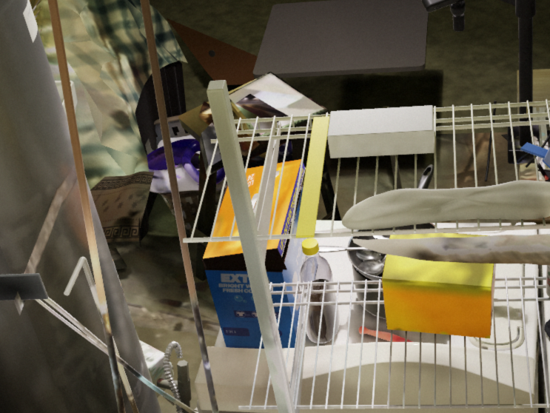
**At what distance from the camera does the flat box near 392,133 appear?**
~5.1 feet

**Tell me the distance from the camera to the yellow strip near 313,175.**
~5.2 feet

**Can you tell how far point 547,282 is from the camera?**
~6.0 feet

**Can you estimate how far the yellow strip near 313,175 is from point 547,282?**
~1.7 feet

**Tell me the distance from the viewpoint to point 286,180.**
~7.3 feet

**distance from point 247,325 to point 207,380?**
~1.7 feet

**distance from camera to point 97,243?**
~6.3 feet

**Compute the norm of the vector from point 286,180 to the flat box near 392,133.**
~2.2 feet

